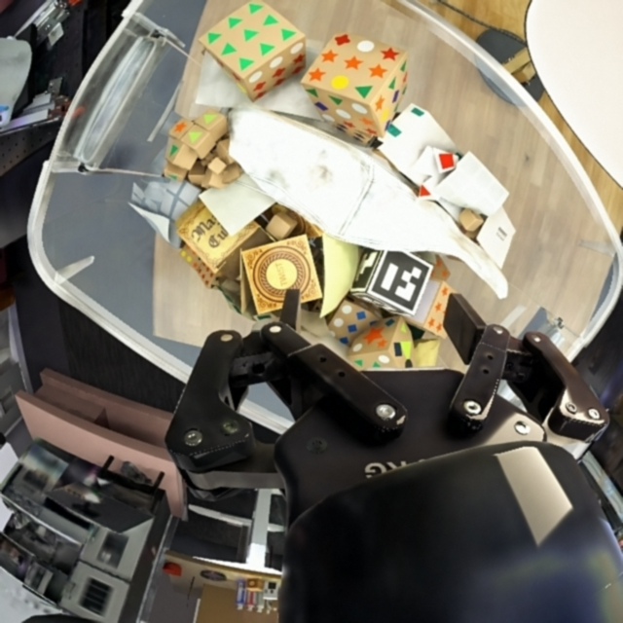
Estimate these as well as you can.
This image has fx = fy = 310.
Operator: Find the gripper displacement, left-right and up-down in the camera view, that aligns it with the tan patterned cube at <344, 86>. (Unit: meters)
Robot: left by 0.015 m / up by 0.127 m
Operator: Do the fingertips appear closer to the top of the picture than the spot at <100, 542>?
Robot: yes
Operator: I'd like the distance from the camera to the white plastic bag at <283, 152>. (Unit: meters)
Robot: 0.198 m
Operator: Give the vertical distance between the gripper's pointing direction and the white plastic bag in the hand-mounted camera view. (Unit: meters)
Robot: up by 0.080 m
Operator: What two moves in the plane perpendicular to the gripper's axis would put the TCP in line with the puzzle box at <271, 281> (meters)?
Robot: left by 0.073 m / down by 0.029 m
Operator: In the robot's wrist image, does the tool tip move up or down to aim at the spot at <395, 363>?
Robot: down
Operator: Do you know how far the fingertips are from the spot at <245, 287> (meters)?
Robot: 0.148 m
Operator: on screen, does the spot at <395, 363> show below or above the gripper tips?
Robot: below
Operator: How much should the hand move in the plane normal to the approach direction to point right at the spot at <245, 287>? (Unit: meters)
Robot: left by 0.099 m / down by 0.041 m
